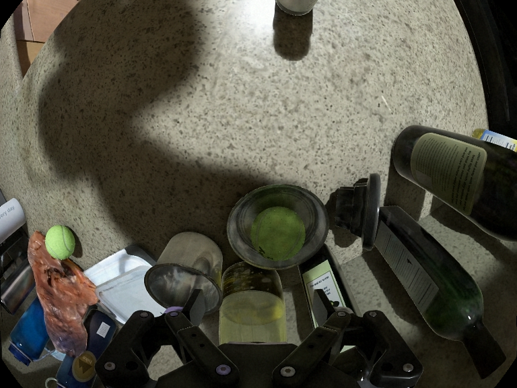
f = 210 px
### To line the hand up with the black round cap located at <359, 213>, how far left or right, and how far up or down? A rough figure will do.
The in-plane displacement between the gripper axis and the black round cap located at <359, 213> amounts to 4 in right and 2 in up.

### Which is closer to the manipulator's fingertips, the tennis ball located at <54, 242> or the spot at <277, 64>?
For the tennis ball located at <54, 242> versus the spot at <277, 64>, the item nearer the tool tip is the spot at <277, 64>.

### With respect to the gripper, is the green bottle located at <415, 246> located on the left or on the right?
In this image, the green bottle located at <415, 246> sits on the gripper's right.

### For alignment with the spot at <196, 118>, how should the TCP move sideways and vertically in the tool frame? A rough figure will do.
You point straight at the spot at <196, 118> after moving 3 in left and 7 in up.

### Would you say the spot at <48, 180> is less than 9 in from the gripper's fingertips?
no

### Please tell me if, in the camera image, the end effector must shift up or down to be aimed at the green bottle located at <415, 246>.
Judging by the wrist camera, the tool tip reaches alignment with the green bottle located at <415, 246> by moving up.

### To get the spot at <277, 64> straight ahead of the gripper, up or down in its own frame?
To aim directly at the spot at <277, 64>, the end effector must shift, in its own frame, up.

